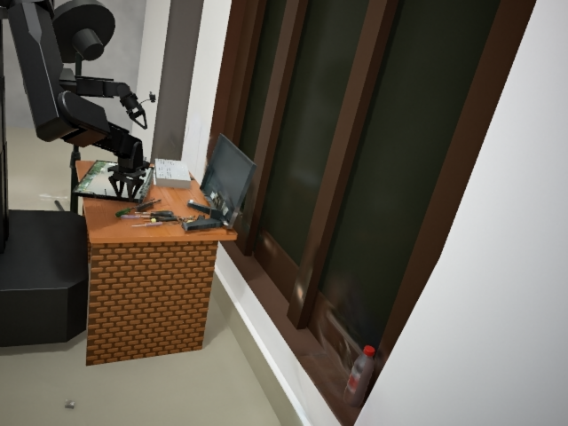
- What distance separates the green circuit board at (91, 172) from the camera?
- Maybe 1.79 meters.
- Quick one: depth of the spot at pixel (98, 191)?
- Approximately 1.64 meters.
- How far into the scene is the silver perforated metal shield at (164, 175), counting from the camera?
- The camera is 1.87 meters from the silver perforated metal shield at (164, 175).
